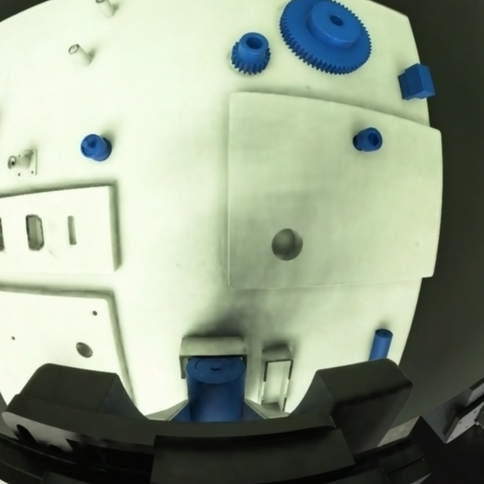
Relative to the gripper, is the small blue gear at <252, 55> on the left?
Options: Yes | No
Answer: No
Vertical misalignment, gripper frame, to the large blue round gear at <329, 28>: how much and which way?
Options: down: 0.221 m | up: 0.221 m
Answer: up: 0.221 m
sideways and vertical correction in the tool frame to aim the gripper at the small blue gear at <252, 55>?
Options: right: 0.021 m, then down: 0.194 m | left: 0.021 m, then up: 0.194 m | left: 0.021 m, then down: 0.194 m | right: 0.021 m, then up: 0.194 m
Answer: right: 0.021 m, then up: 0.194 m
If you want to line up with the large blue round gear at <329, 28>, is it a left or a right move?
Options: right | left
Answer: right
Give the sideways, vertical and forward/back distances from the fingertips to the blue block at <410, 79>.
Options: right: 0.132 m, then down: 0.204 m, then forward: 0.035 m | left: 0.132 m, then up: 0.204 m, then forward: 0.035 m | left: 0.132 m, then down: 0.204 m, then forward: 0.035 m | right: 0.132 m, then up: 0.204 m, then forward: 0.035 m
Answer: right: 0.132 m, then up: 0.204 m, then forward: 0.035 m
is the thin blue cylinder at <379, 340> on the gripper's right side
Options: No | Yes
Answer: Yes
